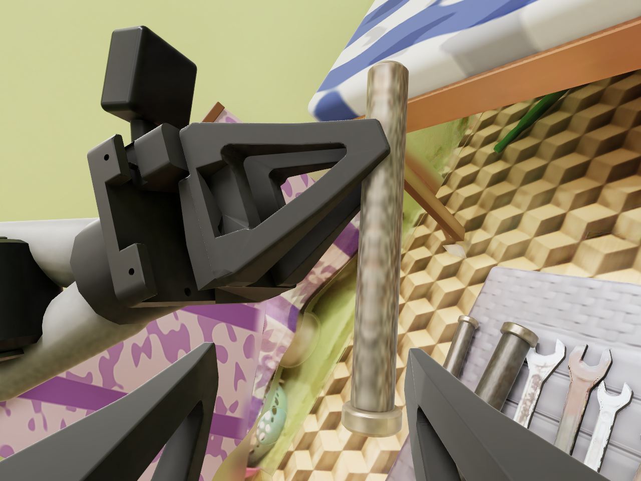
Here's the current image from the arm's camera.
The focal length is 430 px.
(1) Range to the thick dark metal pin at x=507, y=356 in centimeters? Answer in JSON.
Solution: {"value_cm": 45.8}
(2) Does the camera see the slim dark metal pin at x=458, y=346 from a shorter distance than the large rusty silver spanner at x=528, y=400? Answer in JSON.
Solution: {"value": false}
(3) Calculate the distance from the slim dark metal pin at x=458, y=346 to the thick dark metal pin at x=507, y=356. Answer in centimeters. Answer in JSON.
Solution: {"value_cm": 7.2}
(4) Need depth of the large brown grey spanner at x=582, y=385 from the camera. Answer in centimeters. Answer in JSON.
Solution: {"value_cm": 41.3}
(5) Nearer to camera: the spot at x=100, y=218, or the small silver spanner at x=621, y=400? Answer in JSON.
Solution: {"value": "spot at x=100, y=218"}
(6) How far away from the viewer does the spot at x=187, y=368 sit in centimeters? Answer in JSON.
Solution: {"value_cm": 9.2}
